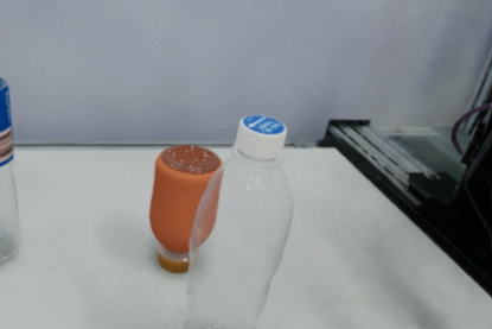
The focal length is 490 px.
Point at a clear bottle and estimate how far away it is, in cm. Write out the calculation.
Pixel: (238, 270)
Edges: (189, 238), (280, 260)
Size in the image = √((280 − 189)² + (260 − 238)²) = 94 px
Actual size ≈ 6.4 cm
Depth = focal length × actual size / size in the image = 490 × 6.4 / 94 = 33.4 cm
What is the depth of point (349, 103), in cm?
88.6
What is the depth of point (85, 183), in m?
0.609
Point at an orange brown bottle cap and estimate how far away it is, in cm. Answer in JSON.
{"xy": [170, 266], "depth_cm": 48.7}
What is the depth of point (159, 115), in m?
0.788
